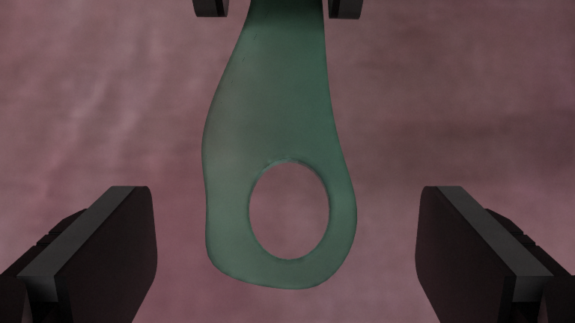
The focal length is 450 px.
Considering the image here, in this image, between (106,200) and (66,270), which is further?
(106,200)

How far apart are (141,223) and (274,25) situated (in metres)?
0.05

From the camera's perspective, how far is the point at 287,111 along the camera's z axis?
0.338 feet

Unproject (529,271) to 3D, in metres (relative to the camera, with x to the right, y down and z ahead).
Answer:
(0.033, 0.015, 0.061)

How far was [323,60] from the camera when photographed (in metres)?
0.11

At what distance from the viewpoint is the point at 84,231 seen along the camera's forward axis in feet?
0.24

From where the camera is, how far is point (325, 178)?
100 mm

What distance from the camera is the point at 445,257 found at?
83 mm

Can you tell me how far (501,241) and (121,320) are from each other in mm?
65

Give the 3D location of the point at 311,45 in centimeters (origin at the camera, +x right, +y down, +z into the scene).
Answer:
(0.6, -2.7, 10.6)

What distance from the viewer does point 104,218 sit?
77 mm

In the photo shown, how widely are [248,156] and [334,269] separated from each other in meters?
0.03

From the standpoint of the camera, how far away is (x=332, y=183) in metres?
0.10

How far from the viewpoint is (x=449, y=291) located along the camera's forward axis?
80 mm

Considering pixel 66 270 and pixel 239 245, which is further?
pixel 239 245

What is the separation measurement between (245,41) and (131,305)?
6.2cm

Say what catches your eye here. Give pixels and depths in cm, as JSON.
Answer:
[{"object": "green utensil", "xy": [288, 114], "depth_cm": 10.3}]

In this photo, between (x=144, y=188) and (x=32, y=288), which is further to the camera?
(x=144, y=188)
